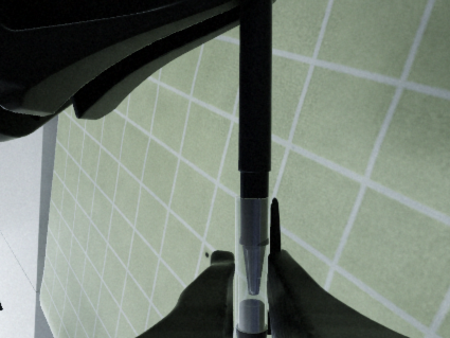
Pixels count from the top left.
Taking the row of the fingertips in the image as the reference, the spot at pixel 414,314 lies below it.
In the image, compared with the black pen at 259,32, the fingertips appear lower.
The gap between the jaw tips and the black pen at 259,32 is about 0.07 m.
